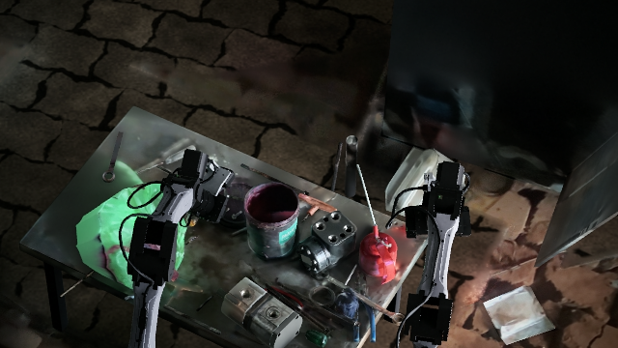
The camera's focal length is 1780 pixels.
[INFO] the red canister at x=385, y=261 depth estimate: 4.1 meters
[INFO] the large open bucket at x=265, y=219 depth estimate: 4.3 meters
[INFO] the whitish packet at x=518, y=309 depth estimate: 4.6 meters
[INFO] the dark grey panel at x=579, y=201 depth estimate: 4.5 meters
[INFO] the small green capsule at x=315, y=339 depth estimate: 4.1 meters
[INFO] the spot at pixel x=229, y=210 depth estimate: 4.3 meters
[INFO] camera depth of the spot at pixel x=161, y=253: 3.8 meters
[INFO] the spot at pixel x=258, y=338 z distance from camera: 4.1 meters
